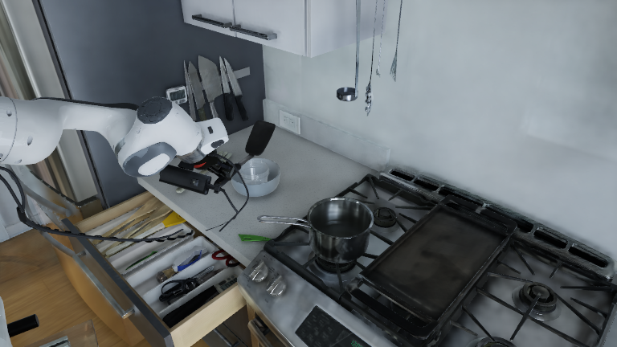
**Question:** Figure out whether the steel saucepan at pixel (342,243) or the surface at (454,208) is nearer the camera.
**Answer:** steel saucepan at pixel (342,243)

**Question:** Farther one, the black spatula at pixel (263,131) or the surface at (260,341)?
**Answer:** black spatula at pixel (263,131)

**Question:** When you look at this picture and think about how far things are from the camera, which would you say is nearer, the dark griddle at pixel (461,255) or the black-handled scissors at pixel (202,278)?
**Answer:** dark griddle

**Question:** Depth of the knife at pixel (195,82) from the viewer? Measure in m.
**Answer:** 1.58

